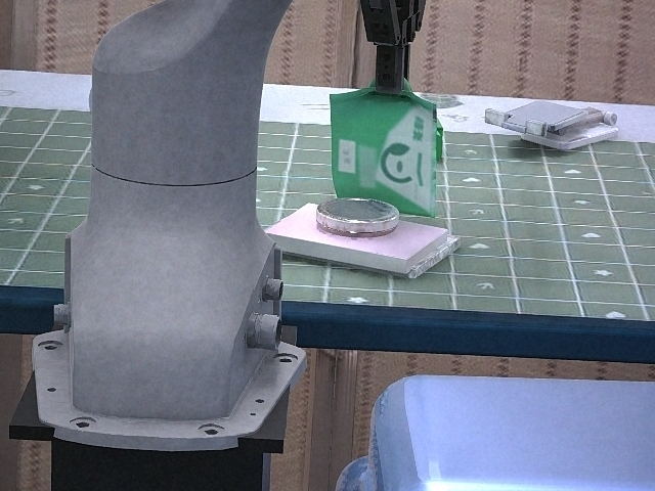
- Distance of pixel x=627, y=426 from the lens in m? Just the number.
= 1.25
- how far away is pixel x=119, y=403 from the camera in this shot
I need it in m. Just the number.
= 1.27
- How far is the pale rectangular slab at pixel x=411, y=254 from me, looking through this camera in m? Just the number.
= 1.58
